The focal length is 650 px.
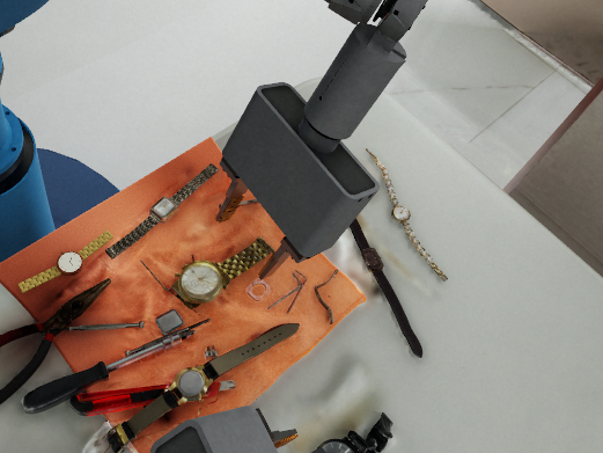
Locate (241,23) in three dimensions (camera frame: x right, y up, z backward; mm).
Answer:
(-188, 632, -1983)

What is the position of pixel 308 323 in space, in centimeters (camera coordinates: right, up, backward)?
(0.7, -10.3, -70.2)

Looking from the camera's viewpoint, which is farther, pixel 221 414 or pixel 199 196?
pixel 199 196

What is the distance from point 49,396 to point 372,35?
42.4 cm

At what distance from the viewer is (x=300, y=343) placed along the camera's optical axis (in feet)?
2.261

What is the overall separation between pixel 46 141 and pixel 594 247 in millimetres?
1273

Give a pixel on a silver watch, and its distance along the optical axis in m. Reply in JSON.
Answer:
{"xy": [164, 207], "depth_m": 0.721}

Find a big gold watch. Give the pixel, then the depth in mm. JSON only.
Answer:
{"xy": [205, 276], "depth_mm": 675}

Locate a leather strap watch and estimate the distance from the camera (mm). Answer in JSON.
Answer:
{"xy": [195, 384], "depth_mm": 621}

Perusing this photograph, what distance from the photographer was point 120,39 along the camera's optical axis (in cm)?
184.1

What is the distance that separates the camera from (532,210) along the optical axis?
1118 millimetres

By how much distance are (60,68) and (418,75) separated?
1.079m

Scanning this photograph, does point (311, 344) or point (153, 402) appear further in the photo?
point (311, 344)

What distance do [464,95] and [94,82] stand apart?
3.692 ft

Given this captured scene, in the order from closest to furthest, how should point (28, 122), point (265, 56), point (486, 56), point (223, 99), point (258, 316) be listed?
point (258, 316)
point (28, 122)
point (223, 99)
point (265, 56)
point (486, 56)

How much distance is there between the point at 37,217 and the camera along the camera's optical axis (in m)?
0.943

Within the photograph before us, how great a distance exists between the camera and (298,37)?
79.04 inches

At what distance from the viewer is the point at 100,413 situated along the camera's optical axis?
1.975 feet

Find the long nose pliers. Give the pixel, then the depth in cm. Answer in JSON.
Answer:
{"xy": [70, 314], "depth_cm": 63.7}

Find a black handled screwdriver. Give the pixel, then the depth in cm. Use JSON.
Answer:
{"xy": [64, 388], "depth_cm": 59.5}

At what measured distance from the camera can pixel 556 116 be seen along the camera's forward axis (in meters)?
2.089

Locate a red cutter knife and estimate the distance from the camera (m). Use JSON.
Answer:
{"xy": [131, 396], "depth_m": 0.611}

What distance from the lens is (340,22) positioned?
208.5cm
